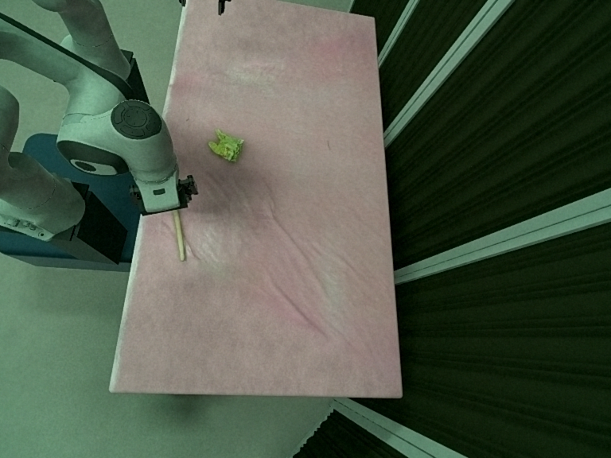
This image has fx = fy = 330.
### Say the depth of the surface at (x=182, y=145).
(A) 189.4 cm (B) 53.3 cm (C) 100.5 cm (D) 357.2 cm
C

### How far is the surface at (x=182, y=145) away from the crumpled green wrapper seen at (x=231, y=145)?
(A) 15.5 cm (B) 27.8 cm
A

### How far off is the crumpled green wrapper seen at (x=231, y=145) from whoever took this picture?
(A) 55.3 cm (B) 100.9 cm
B

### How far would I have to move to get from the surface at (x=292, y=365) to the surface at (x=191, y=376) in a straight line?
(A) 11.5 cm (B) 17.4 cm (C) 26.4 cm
C

